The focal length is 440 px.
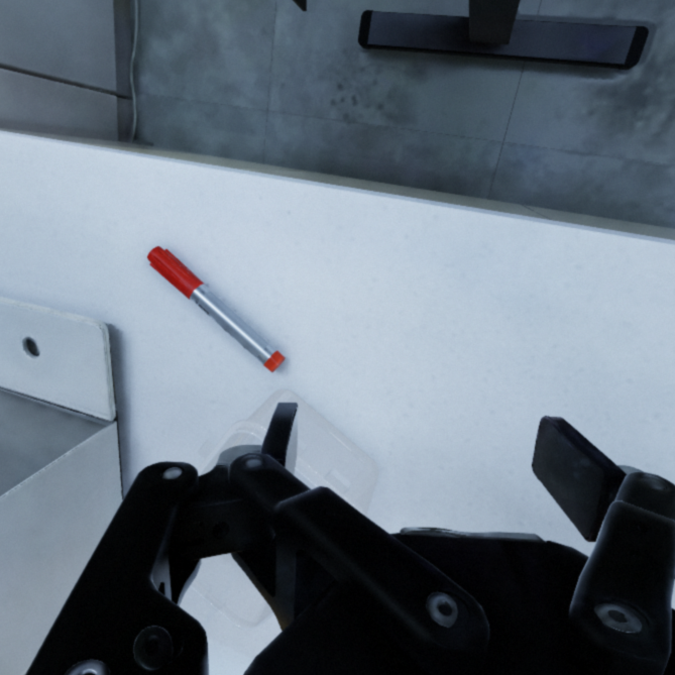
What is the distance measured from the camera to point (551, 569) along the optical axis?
0.085m

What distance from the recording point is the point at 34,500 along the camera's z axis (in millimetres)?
342

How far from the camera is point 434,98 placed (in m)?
1.019

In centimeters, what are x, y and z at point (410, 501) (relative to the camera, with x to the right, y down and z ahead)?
(6.0, 13.8, 36.8)

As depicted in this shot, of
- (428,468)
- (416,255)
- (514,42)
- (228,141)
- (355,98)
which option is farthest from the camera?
(228,141)

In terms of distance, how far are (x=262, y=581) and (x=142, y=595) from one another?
37 mm

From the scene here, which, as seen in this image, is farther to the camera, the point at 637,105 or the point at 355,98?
the point at 355,98

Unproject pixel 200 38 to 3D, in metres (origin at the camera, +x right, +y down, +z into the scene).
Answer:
(-0.359, -0.777, 1.124)

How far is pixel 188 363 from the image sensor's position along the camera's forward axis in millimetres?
390

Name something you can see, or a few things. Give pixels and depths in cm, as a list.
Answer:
- red silver marker (242, 327): 34.5 cm

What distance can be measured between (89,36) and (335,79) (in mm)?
595

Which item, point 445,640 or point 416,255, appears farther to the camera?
point 416,255

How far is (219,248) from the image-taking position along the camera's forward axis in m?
0.344

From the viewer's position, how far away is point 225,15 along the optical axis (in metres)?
1.089

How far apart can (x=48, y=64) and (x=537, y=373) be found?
1.187m

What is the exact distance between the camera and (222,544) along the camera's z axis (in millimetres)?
105

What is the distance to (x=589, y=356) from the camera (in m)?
0.291

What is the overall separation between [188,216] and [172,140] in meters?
1.070
